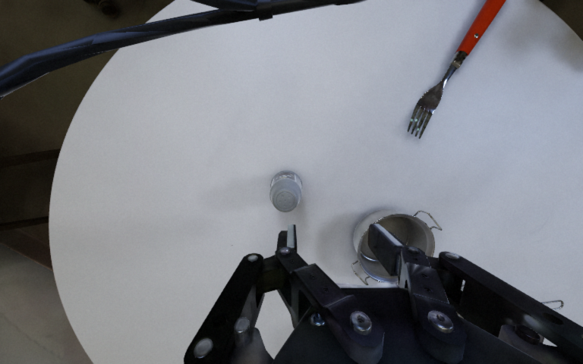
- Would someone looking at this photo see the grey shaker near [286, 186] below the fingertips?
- No.
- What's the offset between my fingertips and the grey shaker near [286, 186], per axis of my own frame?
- Roughly 0.038 meters to the left, 0.029 meters up and 0.047 meters forward.
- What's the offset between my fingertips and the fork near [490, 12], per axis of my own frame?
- Roughly 0.196 meters to the right, 0.220 meters up and 0.100 meters forward.
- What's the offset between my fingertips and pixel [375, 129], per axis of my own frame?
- Roughly 0.081 meters to the right, 0.092 meters up and 0.113 meters forward.
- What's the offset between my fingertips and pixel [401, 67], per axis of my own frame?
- Roughly 0.108 meters to the right, 0.168 meters up and 0.114 meters forward.
